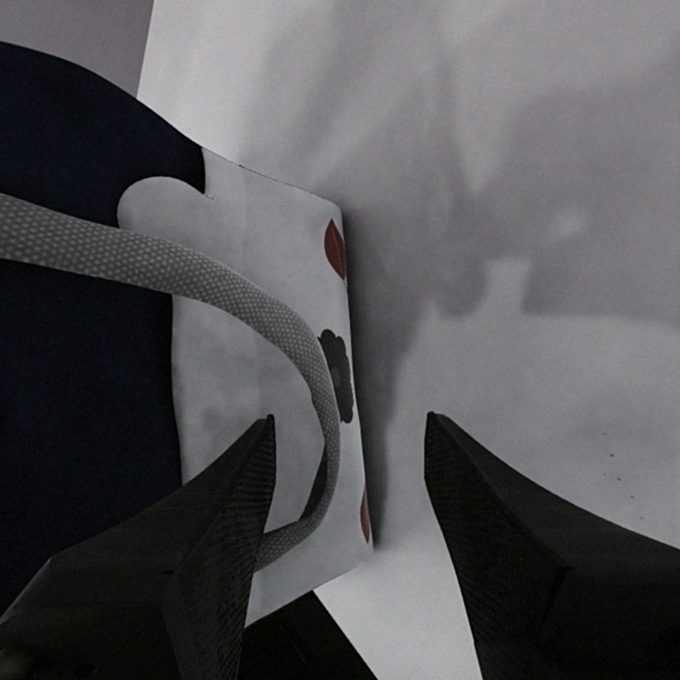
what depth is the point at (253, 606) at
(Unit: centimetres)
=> 15.8
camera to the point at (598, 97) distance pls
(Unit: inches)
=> 5.9
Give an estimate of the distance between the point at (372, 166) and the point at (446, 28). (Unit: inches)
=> 3.2
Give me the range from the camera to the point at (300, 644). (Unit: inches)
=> 17.7
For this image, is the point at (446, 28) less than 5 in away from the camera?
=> No.
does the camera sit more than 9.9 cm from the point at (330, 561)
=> Yes.
